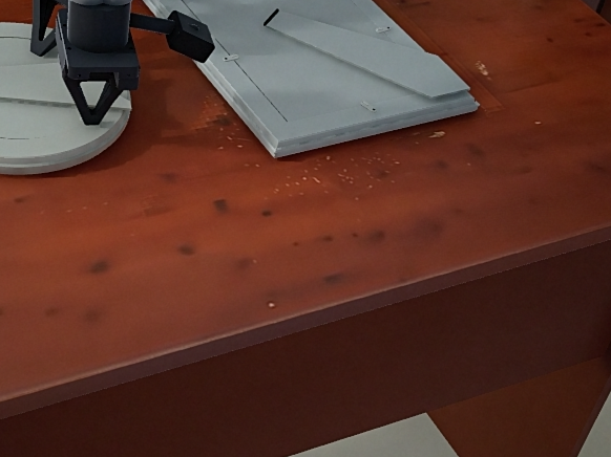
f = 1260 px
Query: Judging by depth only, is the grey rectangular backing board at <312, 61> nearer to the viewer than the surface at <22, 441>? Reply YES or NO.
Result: NO
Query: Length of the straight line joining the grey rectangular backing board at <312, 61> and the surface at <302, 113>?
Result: 0.3 feet
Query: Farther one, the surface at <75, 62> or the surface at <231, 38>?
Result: The surface at <231, 38>
